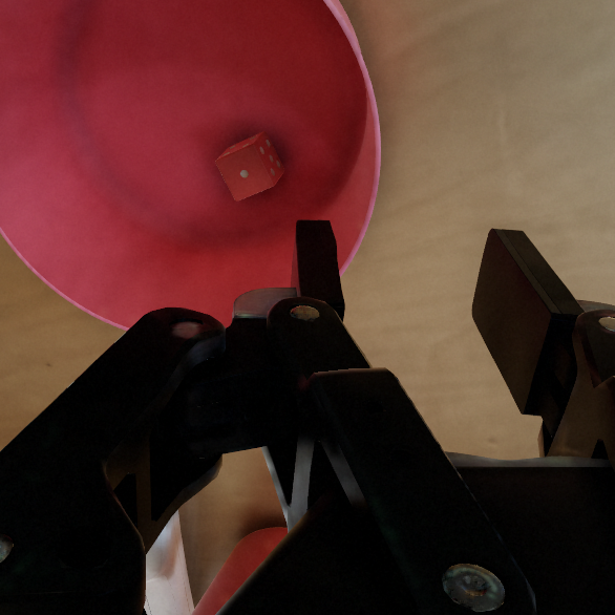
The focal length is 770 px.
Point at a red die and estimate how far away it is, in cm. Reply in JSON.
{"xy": [242, 166], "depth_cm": 23.3}
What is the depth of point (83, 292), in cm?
23.9
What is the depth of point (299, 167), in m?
0.24
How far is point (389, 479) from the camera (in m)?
0.08
